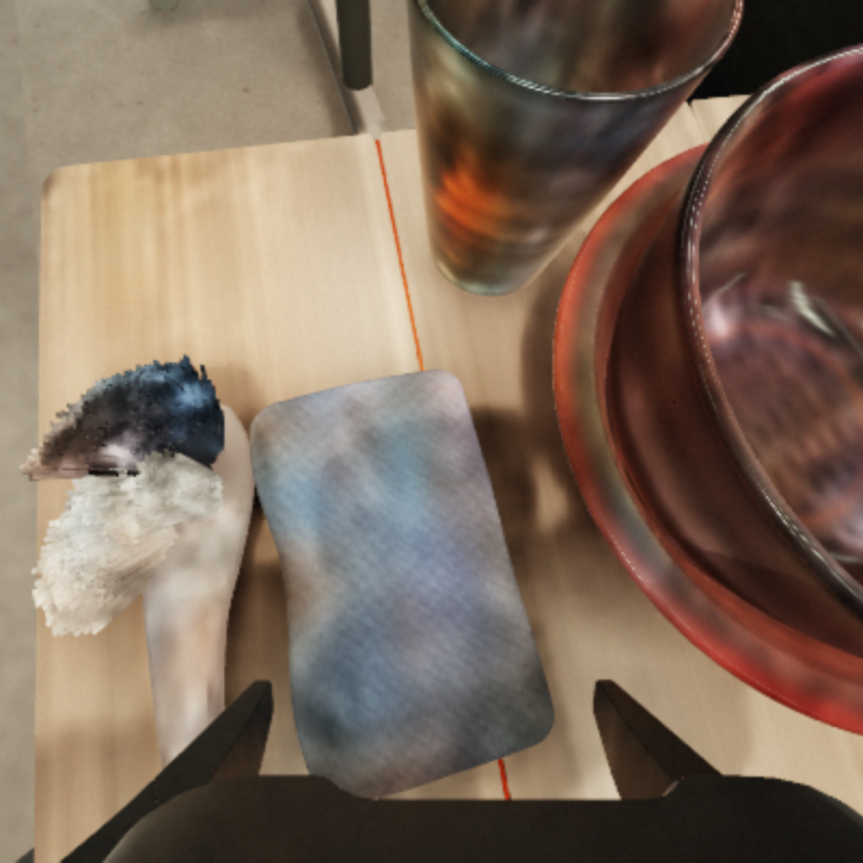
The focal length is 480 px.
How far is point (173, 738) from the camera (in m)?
0.131
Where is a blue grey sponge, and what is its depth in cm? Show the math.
Position in the image: (380, 566)
Endpoints: (331, 388), (441, 778)
Apparent size = sqrt((441 - 331)^2 + (778 - 388)^2) = 405 px
True size ≈ 11.3 cm
Depth = focal length * true size / apparent size = 480 * 11.3 / 405 = 13.4 cm
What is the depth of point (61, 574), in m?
0.136
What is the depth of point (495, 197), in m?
0.130
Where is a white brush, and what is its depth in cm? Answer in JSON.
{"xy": [160, 439], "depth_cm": 13.3}
